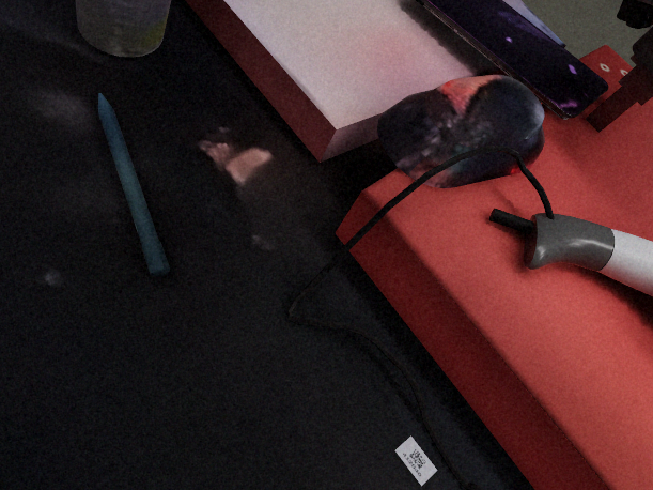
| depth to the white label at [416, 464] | 33 cm |
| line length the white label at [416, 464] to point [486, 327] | 9 cm |
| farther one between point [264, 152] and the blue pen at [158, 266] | Point [264, 152] |
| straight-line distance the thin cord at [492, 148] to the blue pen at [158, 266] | 20 cm |
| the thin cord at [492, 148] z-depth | 35 cm |
